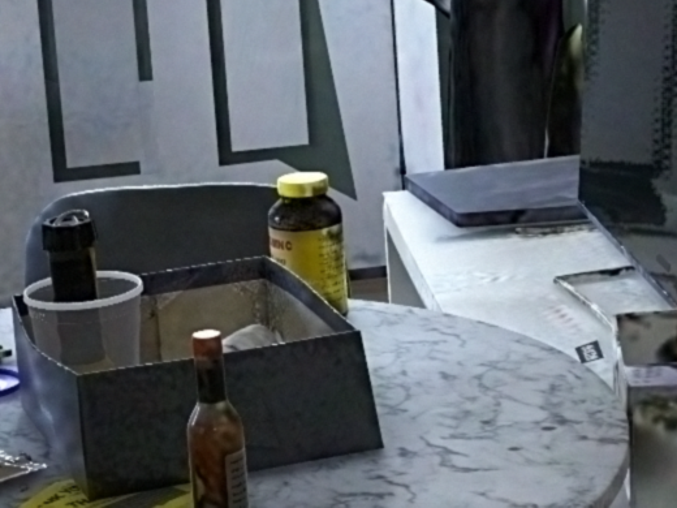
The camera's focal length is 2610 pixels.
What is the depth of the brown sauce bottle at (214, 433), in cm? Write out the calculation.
True size ≈ 4.8 cm
Edge pixels: (187, 435), (243, 431)
Size in pixels = √((243 - 187)² + (435 - 431)²) = 56 px
Depth = focal length × true size / size in pixels = 2610 × 4.8 / 56 = 223.7 cm
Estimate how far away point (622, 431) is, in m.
2.47
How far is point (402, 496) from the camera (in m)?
2.33
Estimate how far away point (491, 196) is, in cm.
383.0
